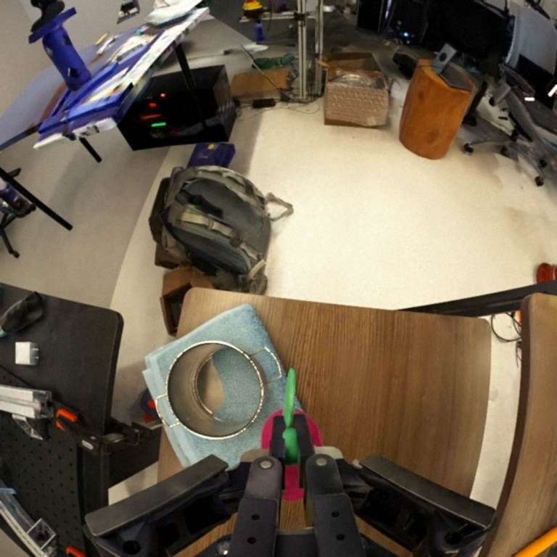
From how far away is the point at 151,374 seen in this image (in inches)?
12.39

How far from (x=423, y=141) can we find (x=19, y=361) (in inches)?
67.36

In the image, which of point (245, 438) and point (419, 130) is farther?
point (419, 130)

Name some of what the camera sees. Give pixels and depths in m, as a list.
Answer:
- white charger [23,355]: 0.294 m
- steel pot [196,376]: 0.300 m

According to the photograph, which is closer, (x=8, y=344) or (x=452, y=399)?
(x=452, y=399)

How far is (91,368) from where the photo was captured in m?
0.30

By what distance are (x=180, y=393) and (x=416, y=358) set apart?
0.944 feet

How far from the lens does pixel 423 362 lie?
312 millimetres

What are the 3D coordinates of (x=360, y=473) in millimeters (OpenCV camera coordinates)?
(31, 74, 82)

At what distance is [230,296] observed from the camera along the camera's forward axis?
14.13 inches

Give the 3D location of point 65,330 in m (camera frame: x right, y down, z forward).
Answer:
(-0.324, 0.079, 0.325)

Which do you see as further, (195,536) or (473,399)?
(473,399)

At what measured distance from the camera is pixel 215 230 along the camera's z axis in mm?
766

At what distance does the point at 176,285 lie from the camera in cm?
91.7

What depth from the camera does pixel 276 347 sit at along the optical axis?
33.4 centimetres

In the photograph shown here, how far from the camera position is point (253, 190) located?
3.021 feet

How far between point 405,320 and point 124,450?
57.1 centimetres

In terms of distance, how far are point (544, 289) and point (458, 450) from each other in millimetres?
244
